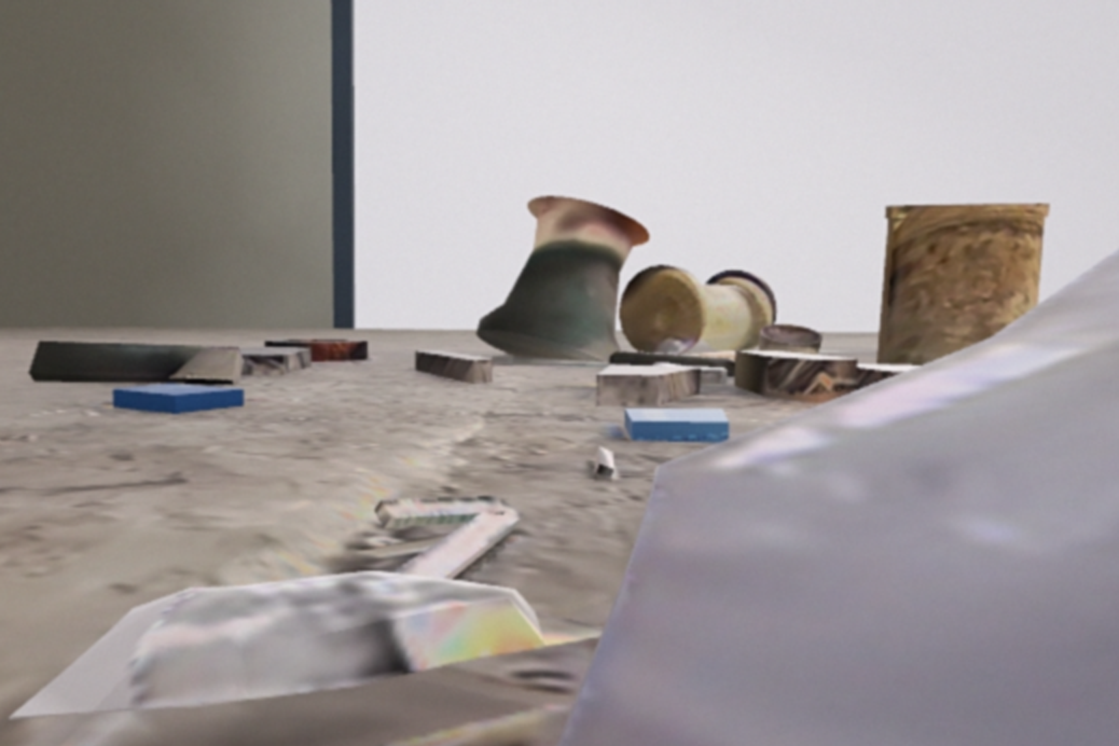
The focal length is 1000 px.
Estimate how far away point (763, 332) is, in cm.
94.5
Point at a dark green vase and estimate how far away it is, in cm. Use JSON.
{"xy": [579, 267], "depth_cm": 122.8}
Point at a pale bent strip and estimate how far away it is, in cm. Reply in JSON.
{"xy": [429, 562], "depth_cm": 21.7}
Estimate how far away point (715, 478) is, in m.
0.149
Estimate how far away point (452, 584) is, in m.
0.145
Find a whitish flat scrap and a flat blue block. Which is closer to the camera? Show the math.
Whitish flat scrap: at (228, 648), depth ~ 12.5 cm
Flat blue block: at (159, 403), depth ~ 59.7 cm
Comparison: 12.5 < 59.7
Closer to the camera: whitish flat scrap
